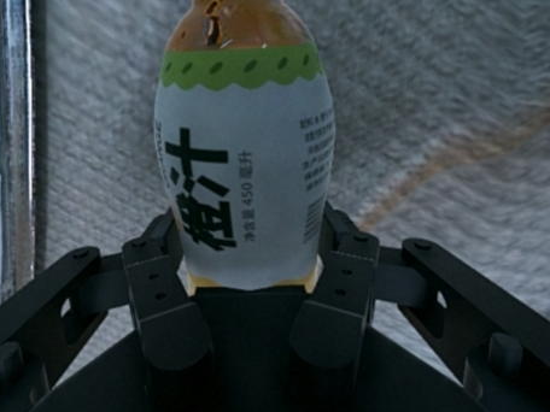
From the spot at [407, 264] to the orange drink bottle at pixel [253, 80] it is 8 centimetres.
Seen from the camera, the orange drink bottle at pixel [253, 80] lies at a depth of 8 centimetres.
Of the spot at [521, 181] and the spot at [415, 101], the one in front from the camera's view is the spot at [415, 101].
